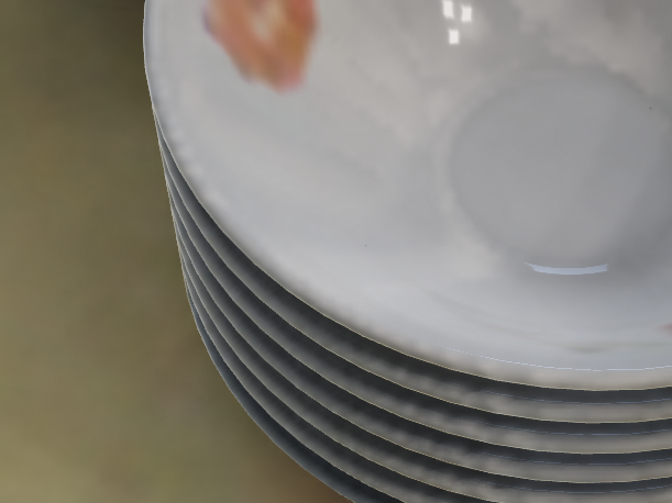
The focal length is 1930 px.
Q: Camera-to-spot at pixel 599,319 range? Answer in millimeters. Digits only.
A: 323
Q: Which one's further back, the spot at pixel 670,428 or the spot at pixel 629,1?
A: spot at pixel 629,1
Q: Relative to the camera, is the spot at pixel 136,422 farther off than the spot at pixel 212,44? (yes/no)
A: Yes
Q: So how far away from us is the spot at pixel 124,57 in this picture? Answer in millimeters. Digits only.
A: 468
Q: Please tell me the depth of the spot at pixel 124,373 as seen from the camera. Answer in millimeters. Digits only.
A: 419
